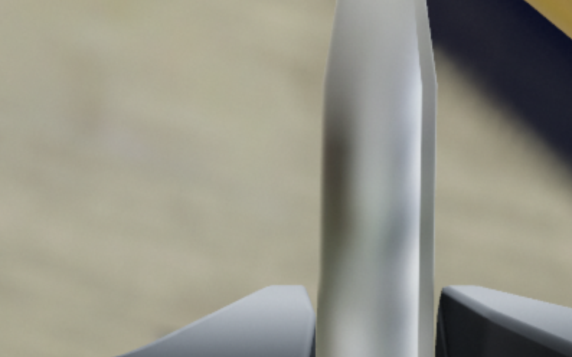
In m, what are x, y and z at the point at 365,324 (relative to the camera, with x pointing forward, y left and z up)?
(0.073, -0.005, -0.009)

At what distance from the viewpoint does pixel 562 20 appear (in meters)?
0.139

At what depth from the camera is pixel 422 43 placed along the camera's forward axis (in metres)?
0.073

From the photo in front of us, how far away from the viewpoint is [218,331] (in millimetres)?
51

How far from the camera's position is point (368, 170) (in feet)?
0.237

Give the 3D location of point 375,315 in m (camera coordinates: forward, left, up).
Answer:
(0.073, -0.006, -0.009)

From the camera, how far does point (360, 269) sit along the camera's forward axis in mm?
73

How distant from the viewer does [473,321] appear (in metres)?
0.064

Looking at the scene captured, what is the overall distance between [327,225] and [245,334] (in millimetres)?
25

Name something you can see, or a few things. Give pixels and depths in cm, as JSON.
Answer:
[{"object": "screwdriver", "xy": [383, 279], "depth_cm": 7.3}]

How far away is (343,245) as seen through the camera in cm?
7.3

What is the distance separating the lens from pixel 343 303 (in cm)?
7.4
